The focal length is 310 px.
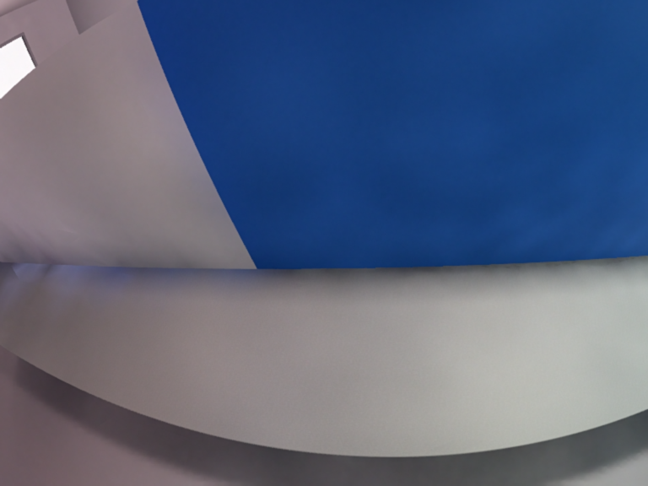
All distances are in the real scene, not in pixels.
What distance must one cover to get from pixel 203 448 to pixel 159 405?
0.772m

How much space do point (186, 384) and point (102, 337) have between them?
1.322ft

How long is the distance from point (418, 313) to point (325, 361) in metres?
0.260

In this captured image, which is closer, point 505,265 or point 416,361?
point 416,361

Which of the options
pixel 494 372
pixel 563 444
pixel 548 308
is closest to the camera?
pixel 494 372

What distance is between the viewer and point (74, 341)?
0.825 meters

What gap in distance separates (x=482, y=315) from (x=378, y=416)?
358 millimetres

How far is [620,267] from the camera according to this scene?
680 millimetres

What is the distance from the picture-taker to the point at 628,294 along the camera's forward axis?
61.9 cm

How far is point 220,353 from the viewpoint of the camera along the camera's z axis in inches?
29.52

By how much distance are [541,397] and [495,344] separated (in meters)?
0.180

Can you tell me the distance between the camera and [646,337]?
51.8cm

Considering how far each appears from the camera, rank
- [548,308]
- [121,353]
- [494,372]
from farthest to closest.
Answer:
[121,353] > [548,308] > [494,372]

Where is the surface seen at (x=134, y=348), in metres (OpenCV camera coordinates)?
(-0.573, 0.318, 0.788)

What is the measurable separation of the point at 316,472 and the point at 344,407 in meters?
0.768

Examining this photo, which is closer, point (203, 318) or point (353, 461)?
point (203, 318)

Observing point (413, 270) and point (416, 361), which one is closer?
point (416, 361)

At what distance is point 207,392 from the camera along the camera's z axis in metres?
0.681

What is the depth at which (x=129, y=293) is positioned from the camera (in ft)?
3.062

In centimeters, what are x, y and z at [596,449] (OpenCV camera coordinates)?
(126.6, 96.0, 82.2)

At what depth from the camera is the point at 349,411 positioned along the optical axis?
24.18 inches

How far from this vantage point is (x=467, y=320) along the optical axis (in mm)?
705

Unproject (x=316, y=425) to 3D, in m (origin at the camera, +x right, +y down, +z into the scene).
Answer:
(-0.016, 0.399, 0.603)
